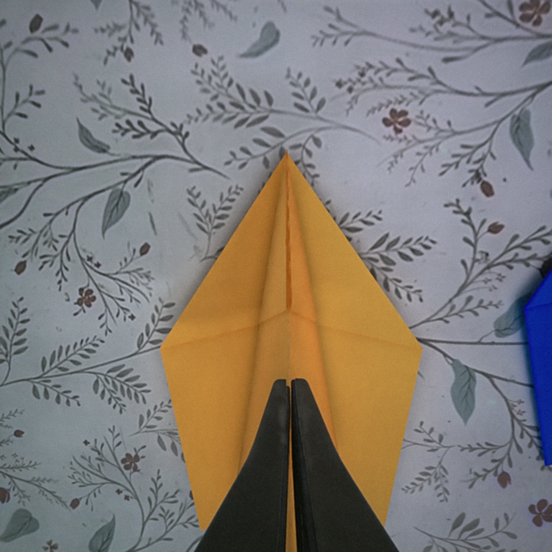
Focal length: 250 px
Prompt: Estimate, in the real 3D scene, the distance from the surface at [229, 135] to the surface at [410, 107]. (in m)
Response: 0.108 metres

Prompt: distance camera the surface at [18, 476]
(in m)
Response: 0.172 metres

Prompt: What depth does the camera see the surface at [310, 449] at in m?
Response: 0.061 metres

